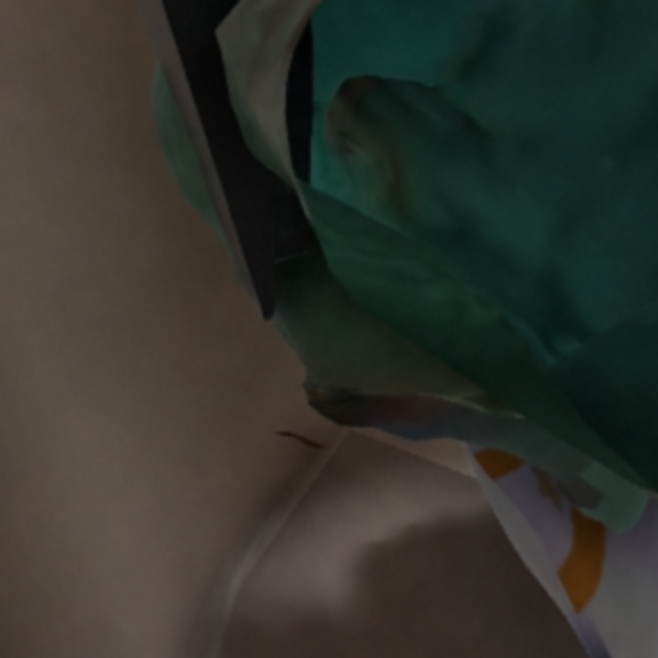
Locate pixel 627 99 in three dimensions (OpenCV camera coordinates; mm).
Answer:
(49, -38, 61)

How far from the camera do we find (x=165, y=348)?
0.417 ft

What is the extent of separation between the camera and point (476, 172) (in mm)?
93

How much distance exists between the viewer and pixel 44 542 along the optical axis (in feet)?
0.320

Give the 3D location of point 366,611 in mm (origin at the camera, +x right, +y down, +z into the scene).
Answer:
(15, 66, 130)

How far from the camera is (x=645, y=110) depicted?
0.198 ft

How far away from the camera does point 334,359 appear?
1.73 inches

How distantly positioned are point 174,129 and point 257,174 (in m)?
0.013

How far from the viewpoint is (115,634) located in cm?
11.1

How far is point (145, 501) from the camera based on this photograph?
122mm

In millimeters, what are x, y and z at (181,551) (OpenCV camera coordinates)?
(-27, 48, 133)

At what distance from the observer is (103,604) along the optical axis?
0.109 metres

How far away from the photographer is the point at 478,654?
4.44 inches

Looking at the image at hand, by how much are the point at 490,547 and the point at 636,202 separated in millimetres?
103
